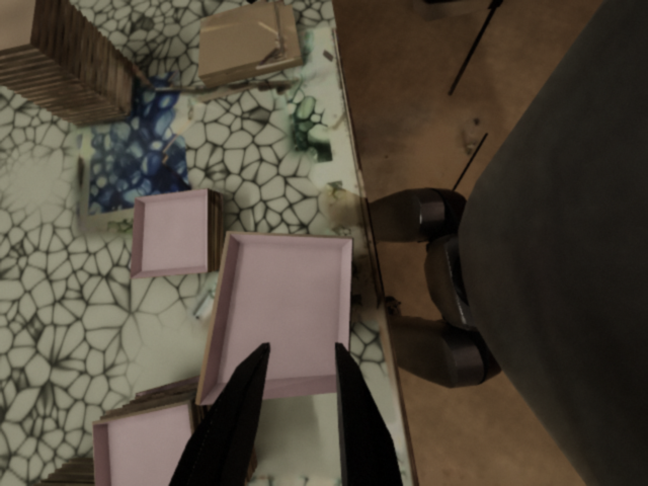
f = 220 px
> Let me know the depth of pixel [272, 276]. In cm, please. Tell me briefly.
About 16.6 cm.
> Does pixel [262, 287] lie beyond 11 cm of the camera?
yep
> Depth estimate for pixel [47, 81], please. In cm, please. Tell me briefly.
I'd estimate 28.0 cm.
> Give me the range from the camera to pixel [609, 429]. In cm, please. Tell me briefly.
I'd say 5.5 cm.
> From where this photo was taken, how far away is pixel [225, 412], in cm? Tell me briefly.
Pixel [225, 412] sits about 7.1 cm away.
